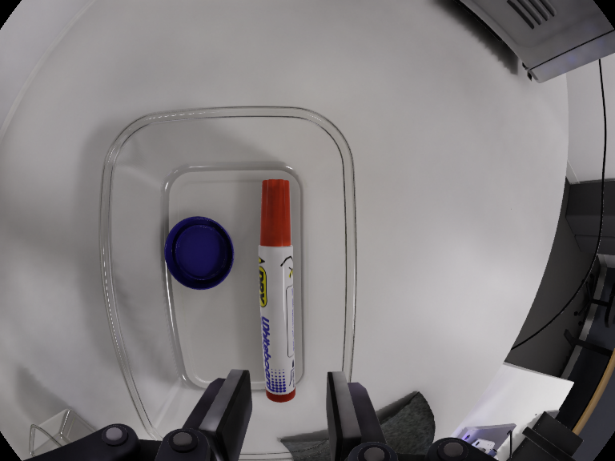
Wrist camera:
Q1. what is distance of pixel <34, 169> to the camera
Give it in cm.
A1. The distance between the lens and pixel <34, 169> is 11.5 cm.

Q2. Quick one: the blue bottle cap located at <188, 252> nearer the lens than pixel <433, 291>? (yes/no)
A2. Yes.

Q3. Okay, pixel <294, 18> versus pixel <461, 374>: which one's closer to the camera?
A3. Of pixel <294, 18> and pixel <461, 374>, the shallower in depth is pixel <294, 18>.

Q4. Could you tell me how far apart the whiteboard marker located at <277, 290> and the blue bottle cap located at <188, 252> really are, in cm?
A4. The 3D distance between the whiteboard marker located at <277, 290> and the blue bottle cap located at <188, 252> comes to 5.8 cm.

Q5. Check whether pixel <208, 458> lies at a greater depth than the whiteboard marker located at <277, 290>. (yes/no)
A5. No.

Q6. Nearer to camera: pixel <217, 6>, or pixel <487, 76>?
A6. Comparing pixel <217, 6> with pixel <487, 76>, the nearer to the camera is pixel <217, 6>.

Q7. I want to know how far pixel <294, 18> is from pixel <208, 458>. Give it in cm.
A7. The actual distance between pixel <294, 18> and pixel <208, 458> is close to 24.2 cm.

